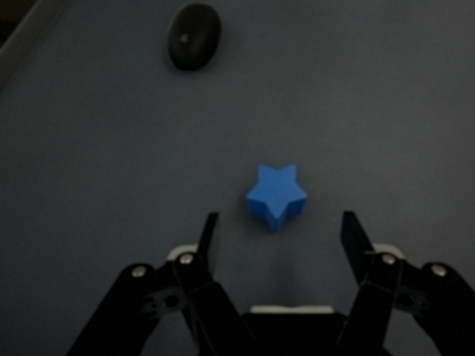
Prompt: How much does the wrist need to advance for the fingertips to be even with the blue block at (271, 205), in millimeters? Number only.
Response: 19

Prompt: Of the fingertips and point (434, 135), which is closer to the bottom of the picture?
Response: the fingertips

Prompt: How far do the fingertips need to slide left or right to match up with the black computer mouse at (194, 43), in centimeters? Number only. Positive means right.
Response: -8.3

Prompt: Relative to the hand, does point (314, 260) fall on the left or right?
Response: right

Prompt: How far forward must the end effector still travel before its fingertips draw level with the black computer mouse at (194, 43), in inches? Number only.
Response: 6.7

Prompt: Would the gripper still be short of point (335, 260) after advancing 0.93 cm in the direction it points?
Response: yep

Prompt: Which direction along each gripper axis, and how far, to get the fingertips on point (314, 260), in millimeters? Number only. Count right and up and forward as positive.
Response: 29, -55, 22

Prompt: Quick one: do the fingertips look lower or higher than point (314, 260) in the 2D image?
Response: higher

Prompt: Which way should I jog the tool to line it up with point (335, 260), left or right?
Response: right

